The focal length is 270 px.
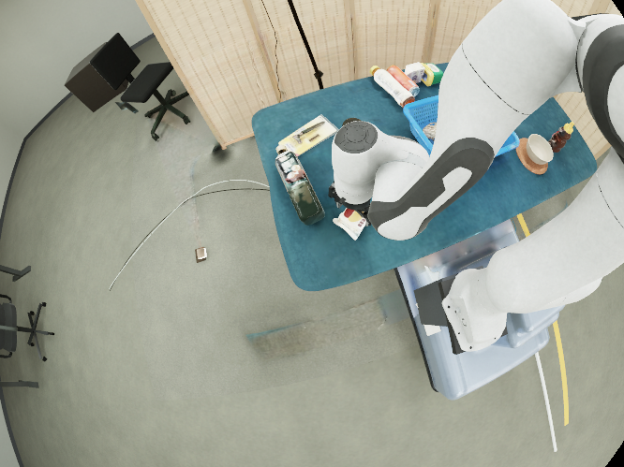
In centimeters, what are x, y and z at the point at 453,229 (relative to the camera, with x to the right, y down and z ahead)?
(41.5, -1.0, 71.2)

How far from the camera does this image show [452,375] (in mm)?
880

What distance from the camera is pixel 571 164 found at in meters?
0.703

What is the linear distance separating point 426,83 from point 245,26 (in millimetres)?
924

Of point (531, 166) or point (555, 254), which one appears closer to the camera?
point (555, 254)

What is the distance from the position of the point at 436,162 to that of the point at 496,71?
0.129 metres

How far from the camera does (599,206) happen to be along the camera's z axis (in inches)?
6.76

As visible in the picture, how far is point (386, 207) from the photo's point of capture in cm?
39.3

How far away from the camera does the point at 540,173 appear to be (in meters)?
0.711

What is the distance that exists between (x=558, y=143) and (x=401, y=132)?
66.2 cm

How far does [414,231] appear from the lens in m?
0.404

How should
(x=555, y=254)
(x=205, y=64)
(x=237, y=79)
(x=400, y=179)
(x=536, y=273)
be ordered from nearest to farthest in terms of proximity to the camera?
(x=555, y=254), (x=536, y=273), (x=400, y=179), (x=205, y=64), (x=237, y=79)

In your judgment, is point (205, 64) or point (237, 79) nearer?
point (205, 64)

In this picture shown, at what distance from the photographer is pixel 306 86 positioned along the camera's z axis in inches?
61.24

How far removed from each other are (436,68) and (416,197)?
33.43 inches

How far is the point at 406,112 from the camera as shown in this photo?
2.398ft

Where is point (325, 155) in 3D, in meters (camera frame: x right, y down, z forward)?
(0.045, -0.250, 0.840)
